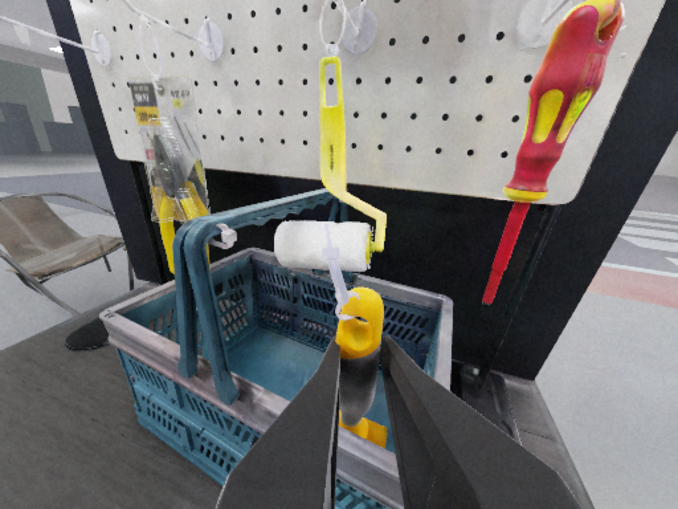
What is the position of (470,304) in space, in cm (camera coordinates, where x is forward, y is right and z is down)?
(34.1, 18.5, 7.0)

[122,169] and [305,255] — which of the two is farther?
[122,169]

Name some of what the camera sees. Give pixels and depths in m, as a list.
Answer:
- yellow paint roller [290, 245]: 0.199 m
- blue basket [249, 390]: 0.168 m
- yellow handled pliers [162, 113]: 0.230 m

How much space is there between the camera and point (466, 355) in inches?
14.74

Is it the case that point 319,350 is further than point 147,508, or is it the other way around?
point 319,350

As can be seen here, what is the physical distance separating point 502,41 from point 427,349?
31.3 cm

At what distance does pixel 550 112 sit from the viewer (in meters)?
0.136

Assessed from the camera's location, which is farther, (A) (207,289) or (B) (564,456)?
(B) (564,456)

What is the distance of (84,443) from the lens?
257 millimetres

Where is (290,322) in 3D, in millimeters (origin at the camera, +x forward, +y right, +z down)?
(394, -78, 111)

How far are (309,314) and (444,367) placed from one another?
22.3 cm

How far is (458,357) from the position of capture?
379 mm

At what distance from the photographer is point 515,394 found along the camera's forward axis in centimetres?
34.0

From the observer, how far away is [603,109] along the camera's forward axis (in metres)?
0.194

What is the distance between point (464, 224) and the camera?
11.97 inches

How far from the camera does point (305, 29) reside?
0.237 metres

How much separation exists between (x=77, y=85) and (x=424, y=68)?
1.781 ft

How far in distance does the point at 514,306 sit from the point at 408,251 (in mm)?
137
